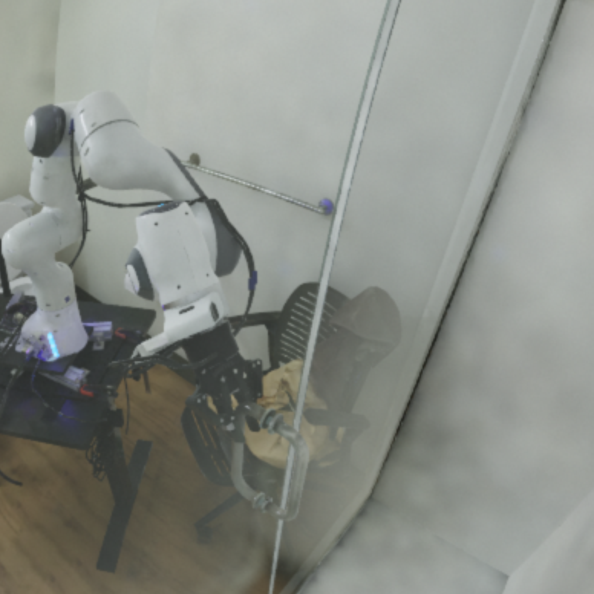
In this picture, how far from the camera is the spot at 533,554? 138cm
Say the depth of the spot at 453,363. 136cm
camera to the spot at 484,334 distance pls 127cm
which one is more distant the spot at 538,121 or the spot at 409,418 the spot at 409,418
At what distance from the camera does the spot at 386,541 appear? 163cm
